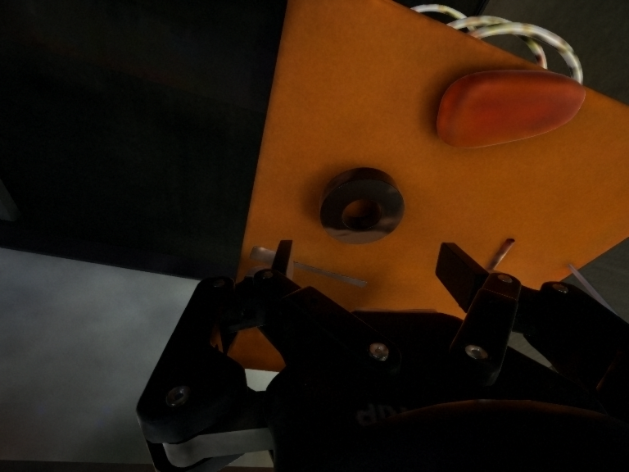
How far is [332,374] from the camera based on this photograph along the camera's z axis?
7.2cm

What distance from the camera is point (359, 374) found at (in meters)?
0.071

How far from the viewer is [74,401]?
0.730 meters

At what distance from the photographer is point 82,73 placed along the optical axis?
0.664 m

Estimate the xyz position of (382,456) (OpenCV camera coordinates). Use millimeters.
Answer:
(9, 29, 36)

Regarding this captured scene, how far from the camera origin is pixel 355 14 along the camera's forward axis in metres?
0.158

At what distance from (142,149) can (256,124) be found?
35.6 cm

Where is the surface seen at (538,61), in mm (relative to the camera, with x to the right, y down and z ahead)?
(221, -171, 266)

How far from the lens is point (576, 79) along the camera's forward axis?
23.2 cm

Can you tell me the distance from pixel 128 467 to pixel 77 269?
82.5 cm

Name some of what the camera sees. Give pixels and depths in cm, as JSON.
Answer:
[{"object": "grey strip", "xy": [340, 276], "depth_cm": 32.8}, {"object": "pencil", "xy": [499, 257], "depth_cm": 30.1}, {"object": "orange-red rounded block", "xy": [480, 121], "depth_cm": 18.1}]

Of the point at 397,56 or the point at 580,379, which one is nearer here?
the point at 580,379

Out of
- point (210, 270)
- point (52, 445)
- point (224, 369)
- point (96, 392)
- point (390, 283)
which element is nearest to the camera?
point (224, 369)

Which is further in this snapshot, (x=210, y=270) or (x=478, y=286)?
(x=210, y=270)

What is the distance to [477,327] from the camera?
8.0 centimetres

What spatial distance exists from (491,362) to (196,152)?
0.888 meters

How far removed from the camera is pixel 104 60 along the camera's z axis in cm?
64.5
